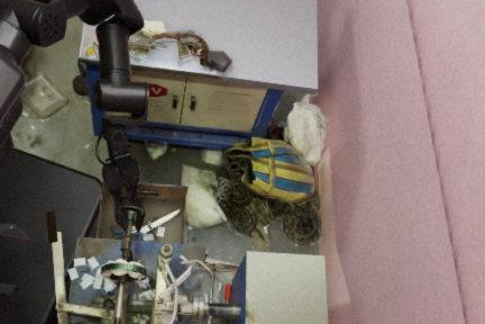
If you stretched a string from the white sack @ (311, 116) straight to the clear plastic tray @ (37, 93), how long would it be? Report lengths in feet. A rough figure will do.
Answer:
4
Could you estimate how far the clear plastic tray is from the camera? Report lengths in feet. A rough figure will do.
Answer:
8
